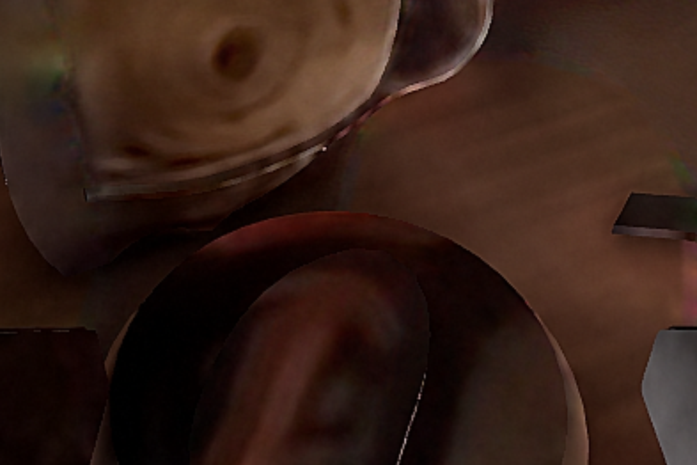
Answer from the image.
Would a move to the left bring the gripper in line with the dark strap near (651, 210)?
Answer: no
Robot, is point (75, 109) under 0.048 m from your finger tips?
Answer: no
How far away is point (289, 160) from the hand's fingertips?
Answer: 0.100 m
How far forward is the dark strap near (651, 210), measured from the fingertips along where the gripper points?
Answer: 0.095 m
is point (683, 224) more right than the gripper fingers
Answer: yes
